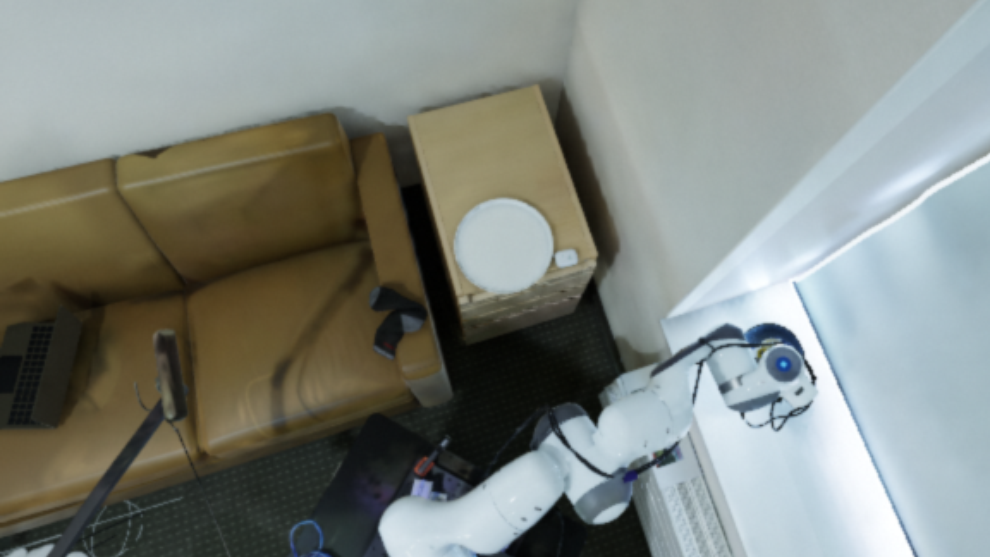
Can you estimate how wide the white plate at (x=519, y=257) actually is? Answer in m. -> 0.26 meters
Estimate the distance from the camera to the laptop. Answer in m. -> 2.09 meters
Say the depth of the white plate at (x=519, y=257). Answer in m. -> 2.03 meters
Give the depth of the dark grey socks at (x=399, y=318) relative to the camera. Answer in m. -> 1.96 meters
